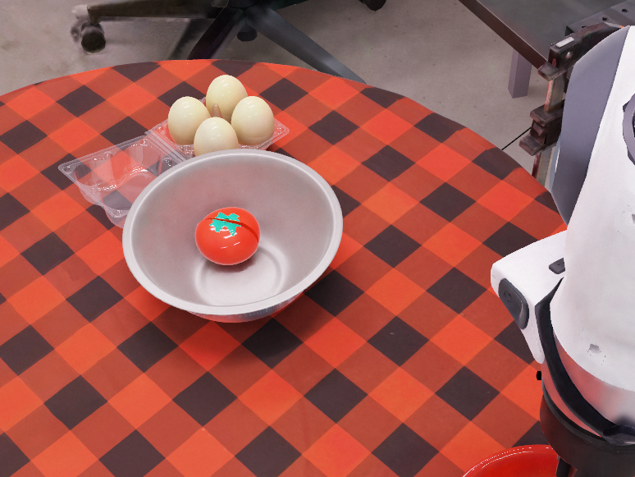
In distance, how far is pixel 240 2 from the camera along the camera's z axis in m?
2.195

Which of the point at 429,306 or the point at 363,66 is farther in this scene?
the point at 363,66

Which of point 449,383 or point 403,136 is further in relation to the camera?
point 403,136

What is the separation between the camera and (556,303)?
485mm

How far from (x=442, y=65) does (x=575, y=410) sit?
6.120ft

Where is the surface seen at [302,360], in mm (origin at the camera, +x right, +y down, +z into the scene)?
(-14, 108, 869)

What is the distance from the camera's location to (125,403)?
848 mm

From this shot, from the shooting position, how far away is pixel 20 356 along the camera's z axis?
0.885 meters

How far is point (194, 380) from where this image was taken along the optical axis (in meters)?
0.860

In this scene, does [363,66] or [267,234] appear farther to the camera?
[363,66]

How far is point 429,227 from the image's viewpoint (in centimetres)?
96.5

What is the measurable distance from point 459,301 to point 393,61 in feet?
4.833

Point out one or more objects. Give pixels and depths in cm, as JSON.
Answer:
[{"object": "red tomato toy", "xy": [222, 246], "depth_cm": 91.0}, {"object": "egg", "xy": [250, 112], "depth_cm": 99.3}]

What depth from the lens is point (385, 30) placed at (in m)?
2.376

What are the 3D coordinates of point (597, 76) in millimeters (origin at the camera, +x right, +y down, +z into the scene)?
(135, -78, 474)

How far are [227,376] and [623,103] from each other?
0.531 meters

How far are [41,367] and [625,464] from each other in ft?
1.793

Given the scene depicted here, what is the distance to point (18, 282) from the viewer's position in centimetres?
94.3
